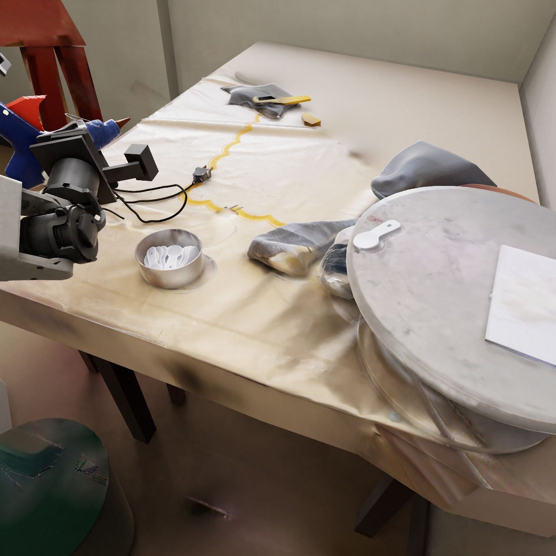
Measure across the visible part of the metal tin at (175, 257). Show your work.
Physical size ≈ 10.0 cm
Edge pixels: (136, 260), (202, 256)
Size in pixels = √((202 - 136)² + (260 - 256)²) = 66 px
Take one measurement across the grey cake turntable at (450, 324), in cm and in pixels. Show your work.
Physical size ≈ 33.0 cm
Edge pixels: (450, 185), (450, 445)
Size in pixels = 445 - 185 = 260 px
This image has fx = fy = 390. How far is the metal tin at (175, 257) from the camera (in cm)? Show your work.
Distance from the camera = focal length · physical size / size in pixels = 390 · 10.0 / 66 = 59.1 cm
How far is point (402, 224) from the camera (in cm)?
48.2
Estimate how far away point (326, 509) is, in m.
1.101
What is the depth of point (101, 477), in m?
0.770
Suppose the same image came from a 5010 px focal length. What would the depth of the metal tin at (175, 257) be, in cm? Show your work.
Distance from the camera = focal length · physical size / size in pixels = 5010 · 10.0 / 66 = 759.1 cm
